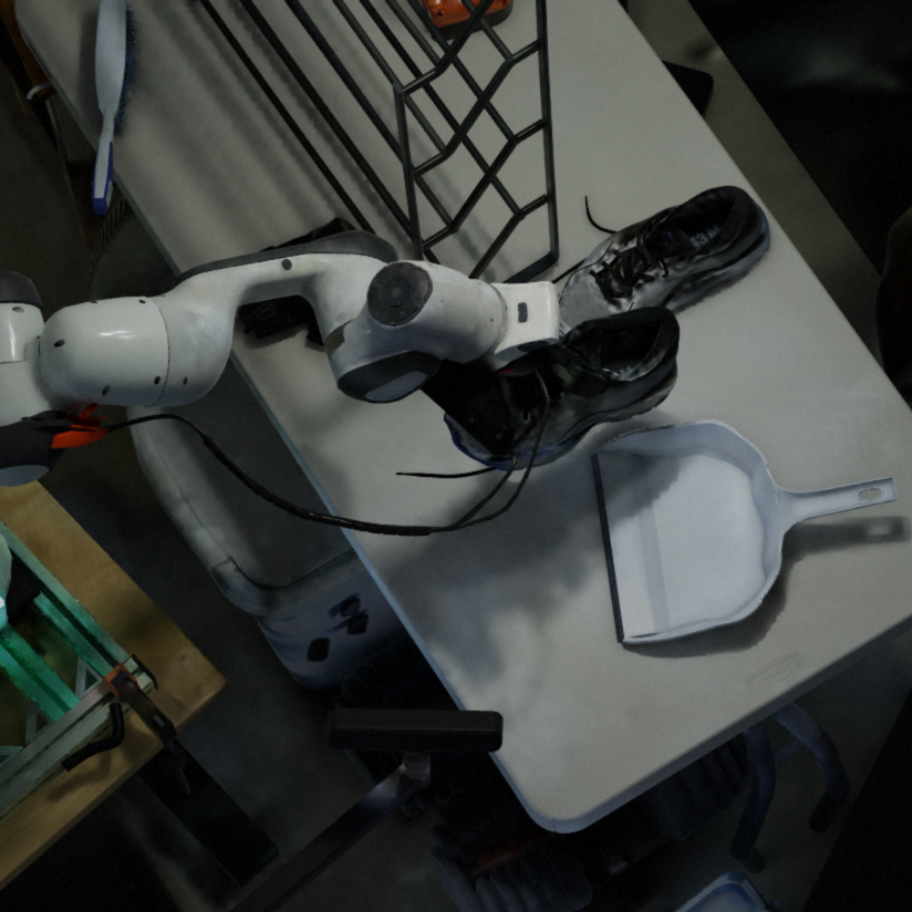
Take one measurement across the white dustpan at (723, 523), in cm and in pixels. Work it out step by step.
Actual span ~ 33.2 cm
Endpoints: (603, 541), (896, 499)
Span in the image = sqrt((896 - 603)**2 + (541 - 499)**2) = 296 px
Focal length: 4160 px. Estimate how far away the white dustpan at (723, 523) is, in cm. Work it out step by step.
Distance from the camera = focal length * actual span / span in the image = 4160 * 33.2 / 296 = 466.6 cm
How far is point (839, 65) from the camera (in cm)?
579.1
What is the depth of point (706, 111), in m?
5.779
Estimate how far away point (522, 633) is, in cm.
464.2
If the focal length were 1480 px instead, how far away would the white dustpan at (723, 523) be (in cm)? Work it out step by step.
Distance from the camera = focal length * actual span / span in the image = 1480 * 33.2 / 296 = 166.0 cm
